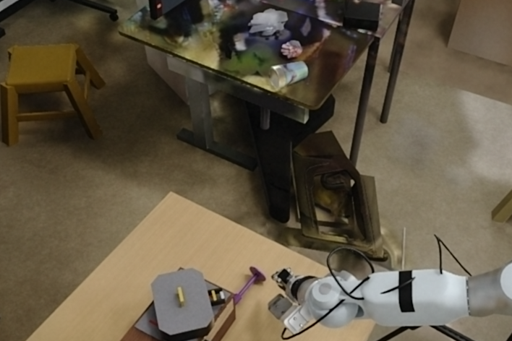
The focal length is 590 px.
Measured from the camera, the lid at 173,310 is 4.1 feet away.
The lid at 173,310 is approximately 0.4 feet in width.
